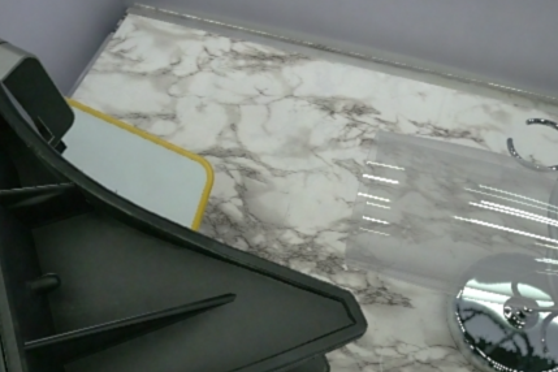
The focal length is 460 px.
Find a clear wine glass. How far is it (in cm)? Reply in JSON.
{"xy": [431, 242], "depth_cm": 15.2}
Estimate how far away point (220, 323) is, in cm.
12.0
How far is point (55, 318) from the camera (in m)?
0.116
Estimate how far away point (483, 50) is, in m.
0.627
